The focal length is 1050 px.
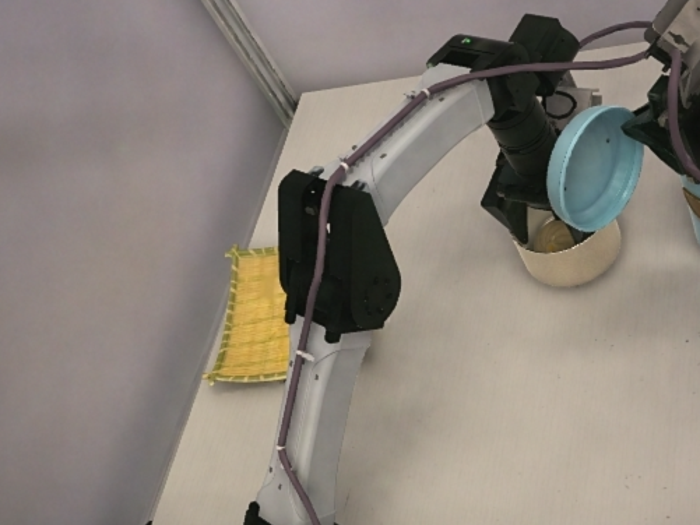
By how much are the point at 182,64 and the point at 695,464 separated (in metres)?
0.86

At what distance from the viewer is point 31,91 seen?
1.19m

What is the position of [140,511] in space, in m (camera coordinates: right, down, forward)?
(-0.260, 0.310, 1.314)

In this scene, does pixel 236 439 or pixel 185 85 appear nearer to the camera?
pixel 236 439

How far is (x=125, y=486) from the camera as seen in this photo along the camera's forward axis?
50.84 inches

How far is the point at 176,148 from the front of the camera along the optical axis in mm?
1421

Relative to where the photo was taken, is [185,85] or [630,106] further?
[185,85]

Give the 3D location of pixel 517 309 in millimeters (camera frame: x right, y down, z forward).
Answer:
(191, 53, 1189)

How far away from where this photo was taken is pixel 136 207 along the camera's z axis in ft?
4.39

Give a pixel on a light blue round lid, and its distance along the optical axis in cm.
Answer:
(600, 179), 93.3 cm

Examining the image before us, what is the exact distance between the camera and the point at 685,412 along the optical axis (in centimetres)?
102.6

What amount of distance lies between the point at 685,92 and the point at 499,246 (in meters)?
0.50

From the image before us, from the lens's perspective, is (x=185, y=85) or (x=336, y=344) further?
(x=185, y=85)

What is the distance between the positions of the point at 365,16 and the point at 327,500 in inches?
30.36

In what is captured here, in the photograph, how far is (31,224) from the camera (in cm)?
117.9

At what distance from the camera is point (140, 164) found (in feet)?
4.43

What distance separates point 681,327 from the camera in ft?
3.56

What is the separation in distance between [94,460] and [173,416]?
0.514 feet
